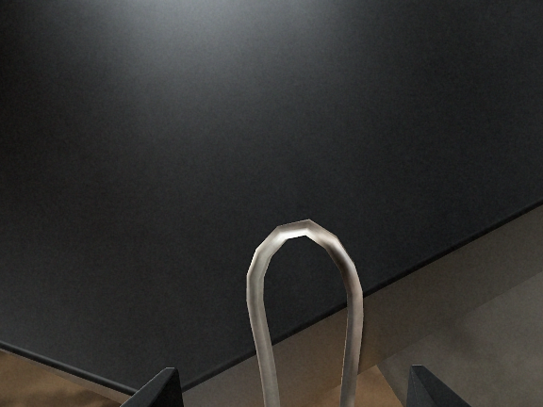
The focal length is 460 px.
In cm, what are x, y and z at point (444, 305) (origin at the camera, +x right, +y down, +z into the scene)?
(11.7, 6.9, 30.8)

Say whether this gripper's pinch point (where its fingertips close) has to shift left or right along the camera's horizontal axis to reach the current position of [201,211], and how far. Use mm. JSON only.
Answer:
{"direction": "left", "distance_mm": 38}

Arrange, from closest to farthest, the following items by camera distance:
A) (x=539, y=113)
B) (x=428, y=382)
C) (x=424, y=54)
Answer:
1. (x=428, y=382)
2. (x=539, y=113)
3. (x=424, y=54)

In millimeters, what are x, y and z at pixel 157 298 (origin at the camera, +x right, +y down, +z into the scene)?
(-48, 40, 200)

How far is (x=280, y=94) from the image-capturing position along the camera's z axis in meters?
0.257

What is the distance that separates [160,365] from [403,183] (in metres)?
0.136

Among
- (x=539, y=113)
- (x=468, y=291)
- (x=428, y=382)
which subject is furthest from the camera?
(x=468, y=291)

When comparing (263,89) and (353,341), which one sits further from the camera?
(263,89)

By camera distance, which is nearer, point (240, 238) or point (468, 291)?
point (240, 238)

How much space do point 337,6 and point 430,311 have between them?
20.6 centimetres

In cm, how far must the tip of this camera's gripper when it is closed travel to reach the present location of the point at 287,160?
14.2

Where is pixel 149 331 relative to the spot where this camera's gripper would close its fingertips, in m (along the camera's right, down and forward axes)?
(-0.055, 0.010, 0.086)

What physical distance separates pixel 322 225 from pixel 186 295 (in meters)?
0.068

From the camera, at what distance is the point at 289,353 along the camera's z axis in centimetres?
21.2

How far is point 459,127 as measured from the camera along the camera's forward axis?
9.34 inches

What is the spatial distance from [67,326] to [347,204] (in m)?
0.133

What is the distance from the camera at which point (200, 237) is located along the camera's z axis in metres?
0.214

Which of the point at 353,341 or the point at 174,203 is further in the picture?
the point at 174,203

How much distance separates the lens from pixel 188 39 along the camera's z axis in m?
0.286

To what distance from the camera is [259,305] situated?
0.107 meters

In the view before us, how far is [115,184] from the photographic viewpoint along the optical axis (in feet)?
0.763

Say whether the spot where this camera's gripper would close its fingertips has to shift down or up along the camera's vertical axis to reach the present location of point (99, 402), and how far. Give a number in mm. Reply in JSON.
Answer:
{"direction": "down", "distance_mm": 130}

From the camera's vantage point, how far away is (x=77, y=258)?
0.212m

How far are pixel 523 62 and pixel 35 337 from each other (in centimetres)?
28.4

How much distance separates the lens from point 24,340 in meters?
0.194

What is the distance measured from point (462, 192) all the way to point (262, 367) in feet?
0.484

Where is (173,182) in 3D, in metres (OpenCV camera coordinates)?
(-0.048, -0.010, 0.231)
